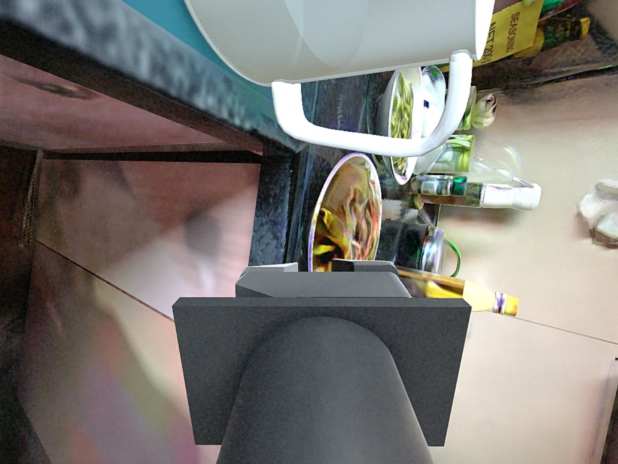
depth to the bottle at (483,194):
22.3 inches
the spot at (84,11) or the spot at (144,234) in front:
the spot at (84,11)
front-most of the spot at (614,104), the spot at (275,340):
the spot at (275,340)
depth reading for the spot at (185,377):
3.9 inches
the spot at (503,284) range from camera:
24.4 inches
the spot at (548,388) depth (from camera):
22.6 inches
